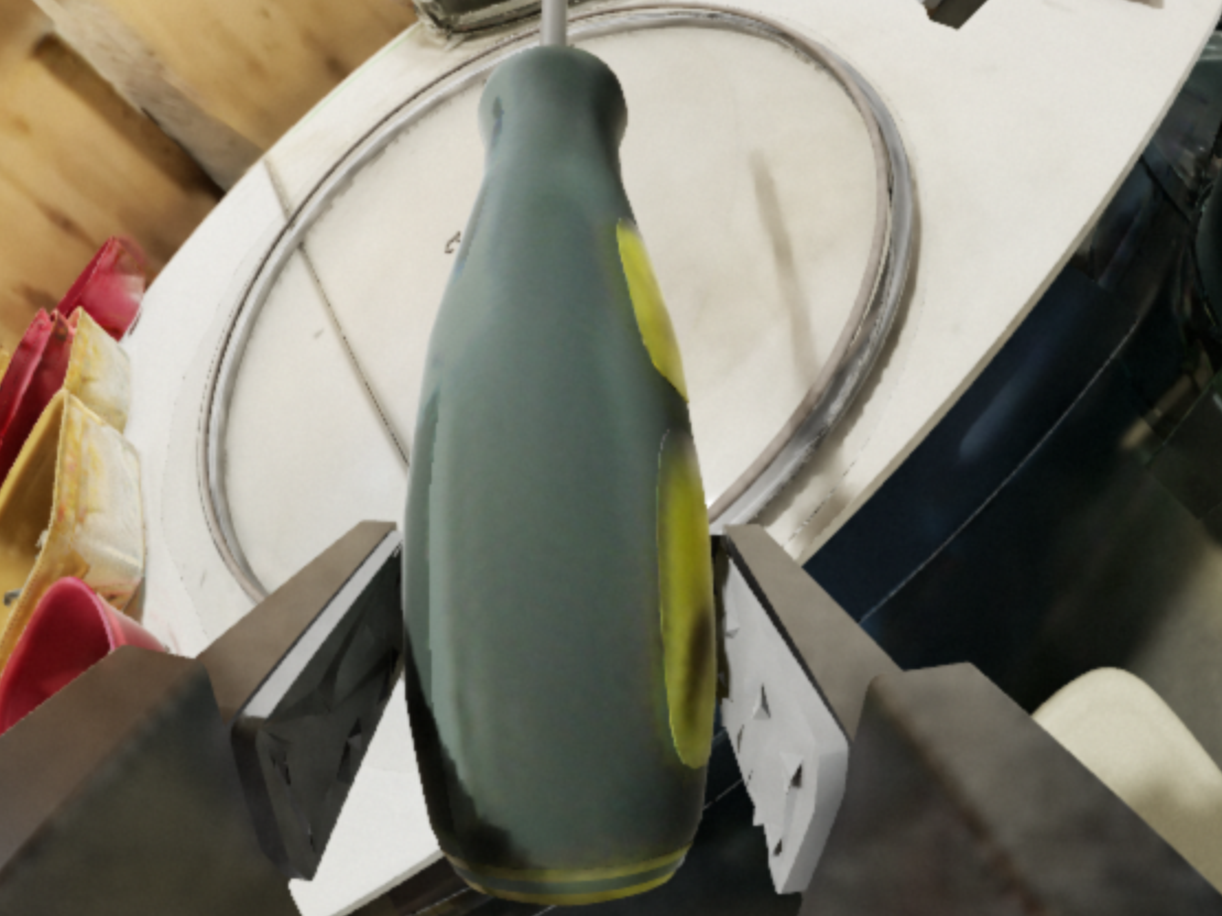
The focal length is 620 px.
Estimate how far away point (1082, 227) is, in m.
0.169
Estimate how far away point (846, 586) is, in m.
0.500
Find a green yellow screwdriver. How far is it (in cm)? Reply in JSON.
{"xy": [602, 448], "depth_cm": 5.4}
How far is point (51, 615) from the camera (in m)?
0.251
